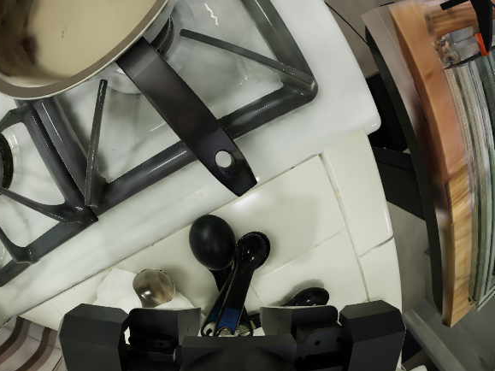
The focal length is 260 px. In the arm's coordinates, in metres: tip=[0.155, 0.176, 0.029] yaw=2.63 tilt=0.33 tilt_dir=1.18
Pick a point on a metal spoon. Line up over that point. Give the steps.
Metal spoon: pixel (160, 283)
Going straight down, the gripper lands at: (229, 298)
Gap right in the picture ~ -0.063 m
Gap up in the picture ~ 0.005 m
Picture right, in the arm's axes = (cos(yaw), sin(yaw)) = (cos(2.63), sin(2.63)) = (-0.872, 0.490)
Picture up, in the arm's axes = (-sin(yaw), cos(yaw)) = (-0.490, -0.872)
Move = gap right * picture right + gap up * picture up = -0.063 * (-0.872, 0.490) + 0.005 * (-0.490, -0.872) = (0.052, -0.035) m
Goal = tip + move = (0.155, 0.176) + (0.052, -0.035) = (0.207, 0.141) m
Length of the move = sqrt(0.052**2 + (-0.035)**2) = 0.063 m
Lined up to begin with (within 0.02 m)? 0.063 >= 0.02, so no
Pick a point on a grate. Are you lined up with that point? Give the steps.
Grate: pixel (74, 220)
Going straight down, the gripper lands at: (229, 298)
Gap right in the picture ~ -0.138 m
Gap up in the picture ~ 0.068 m
Picture right, in the arm's axes = (cos(yaw), sin(yaw)) = (cos(2.63), sin(2.63)) = (-0.872, 0.490)
Picture up, in the arm's axes = (-sin(yaw), cos(yaw)) = (-0.490, -0.872)
Move = gap right * picture right + gap up * picture up = -0.138 * (-0.872, 0.490) + 0.068 * (-0.490, -0.872) = (0.087, -0.127) m
Goal = tip + move = (0.155, 0.176) + (0.087, -0.127) = (0.242, 0.049) m
Length of the move = sqrt(0.087**2 + (-0.127)**2) = 0.154 m
Lined up (within 0.02 m)? 0.154 >= 0.02, so no
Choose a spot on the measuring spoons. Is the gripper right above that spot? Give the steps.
Measuring spoons: pixel (211, 251)
Going straight down, the gripper lands at: (229, 298)
Gap right in the picture ~ -0.015 m
Gap up in the picture ~ 0.045 m
Picture right, in the arm's axes = (cos(yaw), sin(yaw)) = (cos(2.63), sin(2.63)) = (-0.872, 0.490)
Picture up, in the arm's axes = (-sin(yaw), cos(yaw)) = (-0.490, -0.872)
Move = gap right * picture right + gap up * picture up = -0.015 * (-0.872, 0.490) + 0.045 * (-0.490, -0.872) = (-0.009, -0.047) m
Goal = tip + move = (0.155, 0.176) + (-0.009, -0.047) = (0.146, 0.129) m
Length of the move = sqrt((-0.009)**2 + (-0.047)**2) = 0.048 m
Lined up (within 0.02 m)? 0.048 >= 0.02, so no
